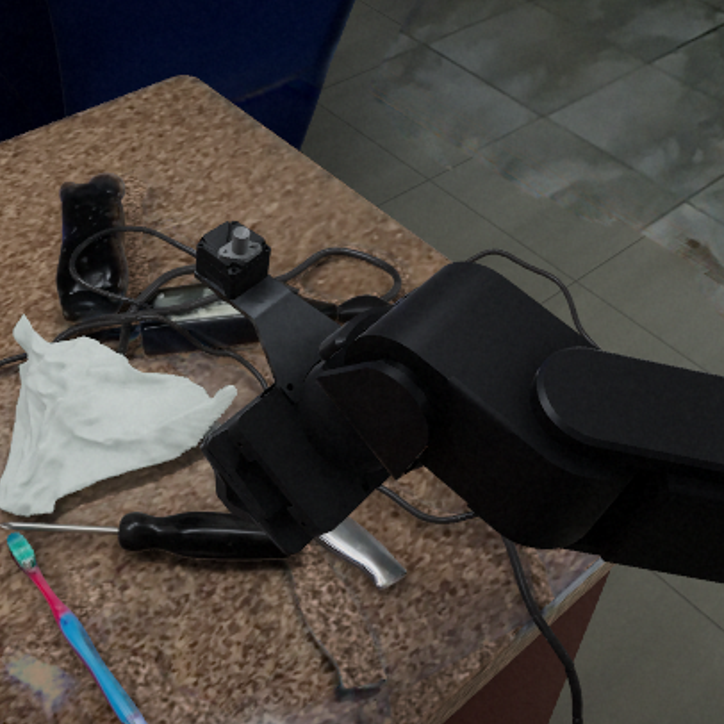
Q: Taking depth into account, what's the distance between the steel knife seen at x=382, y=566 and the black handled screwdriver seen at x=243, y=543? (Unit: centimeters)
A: Somewhere around 9.1 cm.
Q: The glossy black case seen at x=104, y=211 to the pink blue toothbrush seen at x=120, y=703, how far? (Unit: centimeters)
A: Roughly 40.6 cm.
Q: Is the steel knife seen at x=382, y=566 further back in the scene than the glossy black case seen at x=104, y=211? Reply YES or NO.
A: NO
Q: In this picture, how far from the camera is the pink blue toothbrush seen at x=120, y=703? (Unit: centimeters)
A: The pink blue toothbrush seen at x=120, y=703 sits about 59.2 cm away.
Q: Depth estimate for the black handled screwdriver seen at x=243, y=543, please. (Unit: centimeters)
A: It's about 65.2 cm away.
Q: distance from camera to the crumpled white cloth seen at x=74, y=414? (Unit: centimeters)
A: The depth is 69.2 cm.
